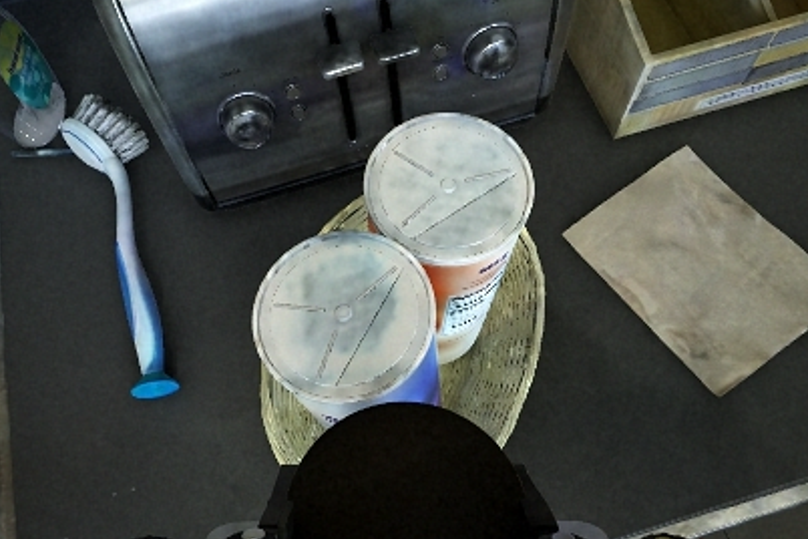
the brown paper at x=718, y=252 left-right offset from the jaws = 0.237 m right
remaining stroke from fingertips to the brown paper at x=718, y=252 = 0.295 m
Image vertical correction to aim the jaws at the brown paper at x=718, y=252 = Up
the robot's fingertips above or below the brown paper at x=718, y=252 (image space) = Below
